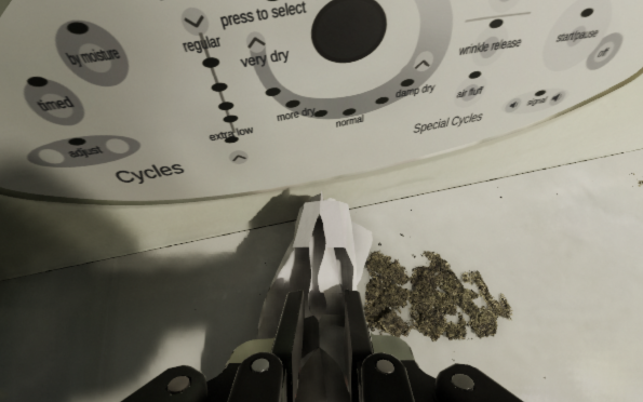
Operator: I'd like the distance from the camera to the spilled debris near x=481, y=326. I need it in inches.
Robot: About 6.1 in
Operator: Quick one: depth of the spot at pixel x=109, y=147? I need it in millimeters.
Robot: About 130 mm
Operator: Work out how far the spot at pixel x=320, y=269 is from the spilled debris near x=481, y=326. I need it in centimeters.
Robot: About 10.8 cm
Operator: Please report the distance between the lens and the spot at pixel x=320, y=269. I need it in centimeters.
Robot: About 12.0 cm
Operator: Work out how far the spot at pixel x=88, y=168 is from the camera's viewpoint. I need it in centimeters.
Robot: About 13.5 cm
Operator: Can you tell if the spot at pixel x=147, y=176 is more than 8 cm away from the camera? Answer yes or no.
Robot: Yes
